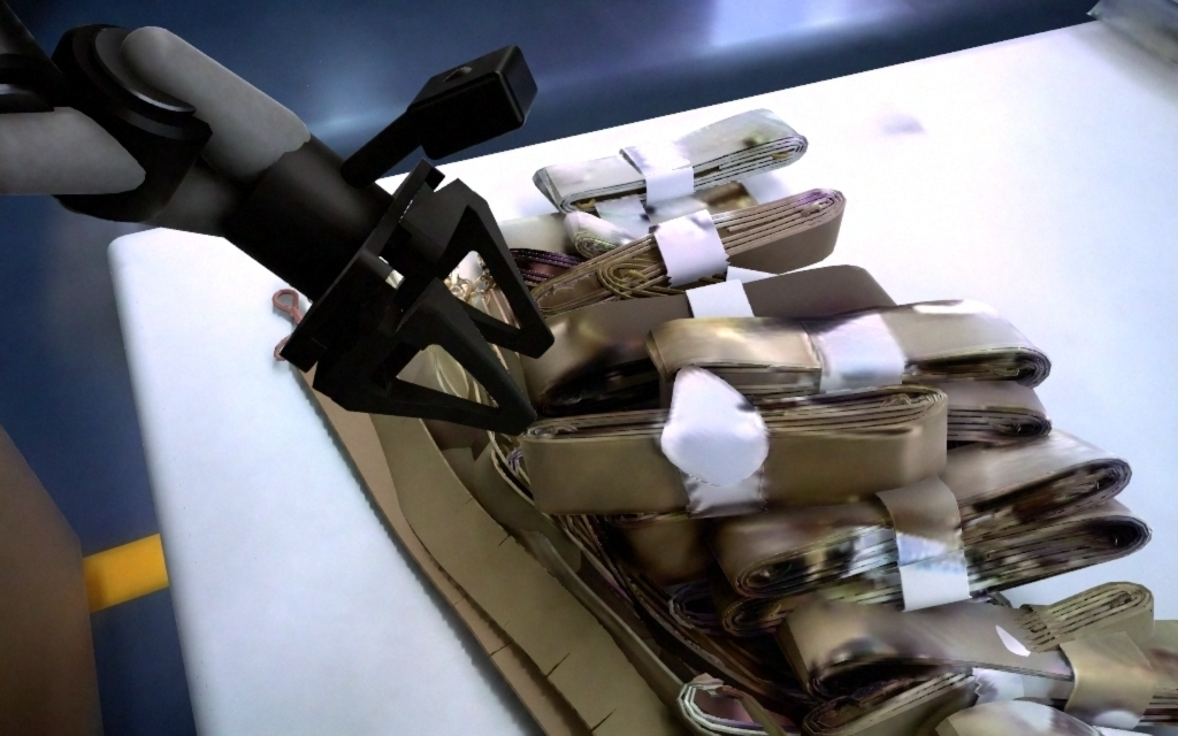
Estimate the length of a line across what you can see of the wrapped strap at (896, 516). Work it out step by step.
Physical span ≈ 18.4 cm
Edge pixels: (721, 567), (1113, 454)
Span in the image = √((1113 - 721)² + (567 - 454)²) = 408 px
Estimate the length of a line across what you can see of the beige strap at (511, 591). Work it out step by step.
Physical span ≈ 3.8 cm
Edge pixels: (486, 613), (542, 565)
Span in the image = √((542 - 486)² + (613 - 565)²) = 74 px
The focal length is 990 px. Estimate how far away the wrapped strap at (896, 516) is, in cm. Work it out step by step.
Depth = focal length × physical span / span in the image = 990 × 18.4 / 408 = 44.6 cm
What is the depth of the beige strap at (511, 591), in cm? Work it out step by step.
Depth = focal length × physical span / span in the image = 990 × 3.8 / 74 = 50.8 cm
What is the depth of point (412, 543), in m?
0.54
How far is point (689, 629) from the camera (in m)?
0.48
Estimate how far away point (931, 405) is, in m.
0.45
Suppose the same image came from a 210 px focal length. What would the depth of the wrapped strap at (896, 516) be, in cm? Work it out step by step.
Depth = focal length × physical span / span in the image = 210 × 18.4 / 408 = 9.5 cm
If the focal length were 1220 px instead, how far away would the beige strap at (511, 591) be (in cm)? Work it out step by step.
Depth = focal length × physical span / span in the image = 1220 × 3.8 / 74 = 62.6 cm
